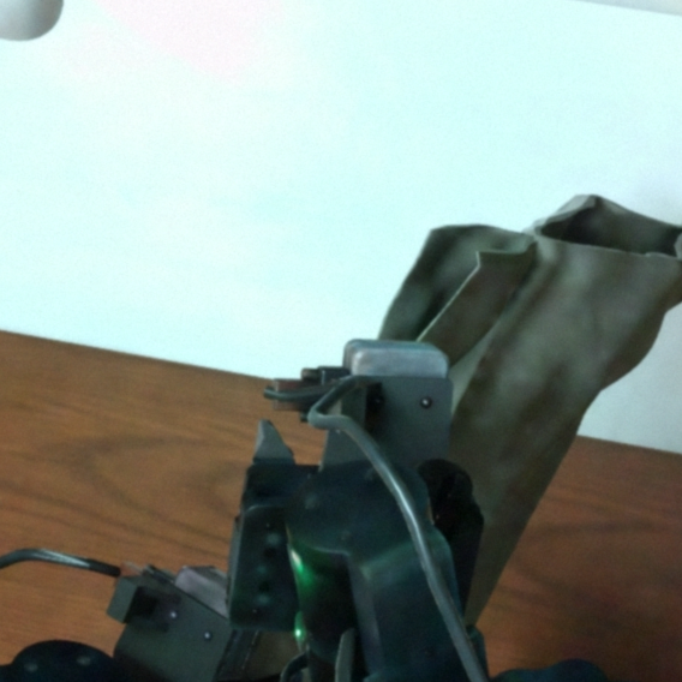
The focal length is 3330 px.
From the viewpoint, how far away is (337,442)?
1.357 m

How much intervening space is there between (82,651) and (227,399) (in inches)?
27.85

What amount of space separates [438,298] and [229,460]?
569mm

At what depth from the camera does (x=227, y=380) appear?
7.125 feet

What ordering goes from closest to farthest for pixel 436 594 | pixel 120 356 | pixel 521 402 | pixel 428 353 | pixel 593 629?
pixel 436 594 < pixel 428 353 < pixel 521 402 < pixel 593 629 < pixel 120 356

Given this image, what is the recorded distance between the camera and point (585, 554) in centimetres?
204.7

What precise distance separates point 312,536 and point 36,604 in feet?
2.616

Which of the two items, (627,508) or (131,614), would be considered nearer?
(131,614)

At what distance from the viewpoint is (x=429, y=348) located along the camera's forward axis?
4.501 feet

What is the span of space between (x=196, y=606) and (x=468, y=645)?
312 mm

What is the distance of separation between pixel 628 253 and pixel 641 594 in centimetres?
41.4

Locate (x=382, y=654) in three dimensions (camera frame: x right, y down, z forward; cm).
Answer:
(1.6, 11.9, 126.0)

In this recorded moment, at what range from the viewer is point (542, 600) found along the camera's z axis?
2.021m

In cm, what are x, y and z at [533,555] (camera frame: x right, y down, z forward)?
(11.8, 13.2, 204.8)

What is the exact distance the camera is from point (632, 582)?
2.028 m

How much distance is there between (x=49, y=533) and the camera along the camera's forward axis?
2080 mm

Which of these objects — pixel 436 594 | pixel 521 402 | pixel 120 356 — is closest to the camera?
pixel 436 594

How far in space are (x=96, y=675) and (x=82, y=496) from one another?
0.657 meters

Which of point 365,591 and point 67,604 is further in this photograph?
point 67,604

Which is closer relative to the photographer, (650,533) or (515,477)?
(515,477)

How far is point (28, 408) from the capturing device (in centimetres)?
216.1

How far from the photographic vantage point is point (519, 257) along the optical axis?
5.099 ft

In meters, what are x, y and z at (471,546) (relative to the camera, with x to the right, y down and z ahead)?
(0.055, 0.087, 1.401)
